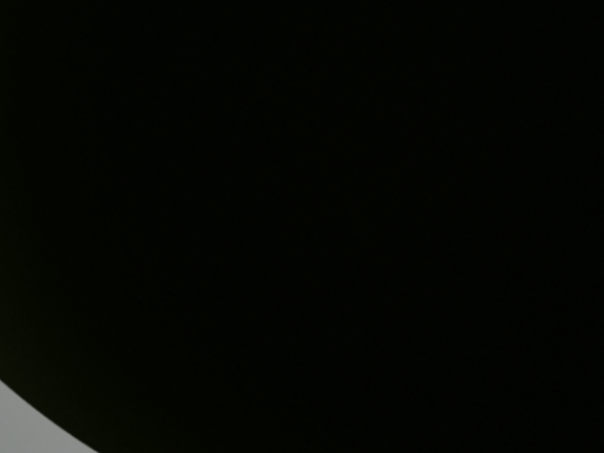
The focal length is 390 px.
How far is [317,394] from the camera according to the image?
540 millimetres

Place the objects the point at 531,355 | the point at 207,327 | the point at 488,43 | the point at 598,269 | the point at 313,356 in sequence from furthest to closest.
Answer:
the point at 207,327, the point at 313,356, the point at 531,355, the point at 598,269, the point at 488,43

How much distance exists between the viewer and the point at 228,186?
1.540ft

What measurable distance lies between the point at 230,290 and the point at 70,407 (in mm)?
851

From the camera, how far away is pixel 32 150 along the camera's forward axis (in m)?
0.613

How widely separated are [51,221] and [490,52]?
75.8 centimetres

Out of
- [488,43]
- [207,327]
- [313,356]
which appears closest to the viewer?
[488,43]

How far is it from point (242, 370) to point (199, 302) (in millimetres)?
124

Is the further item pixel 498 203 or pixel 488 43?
pixel 498 203

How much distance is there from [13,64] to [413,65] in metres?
0.738

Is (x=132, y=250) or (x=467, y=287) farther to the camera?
(x=132, y=250)

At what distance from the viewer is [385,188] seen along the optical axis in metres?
0.400

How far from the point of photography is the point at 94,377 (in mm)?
785

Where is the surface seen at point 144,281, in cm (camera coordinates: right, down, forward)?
(-25.3, 8.9, 58.7)

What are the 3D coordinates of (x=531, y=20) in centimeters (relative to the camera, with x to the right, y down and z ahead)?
(21.4, -19.8, 28.9)

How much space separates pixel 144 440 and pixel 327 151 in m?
0.843

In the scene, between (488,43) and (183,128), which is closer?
(488,43)

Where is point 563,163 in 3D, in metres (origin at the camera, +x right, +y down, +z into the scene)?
(0.259, -0.061, 0.323)

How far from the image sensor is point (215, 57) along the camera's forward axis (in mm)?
421

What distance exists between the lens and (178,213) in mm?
513

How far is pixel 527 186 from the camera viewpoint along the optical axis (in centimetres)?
34.5

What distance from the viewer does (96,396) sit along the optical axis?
82.2cm

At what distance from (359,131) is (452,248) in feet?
0.526
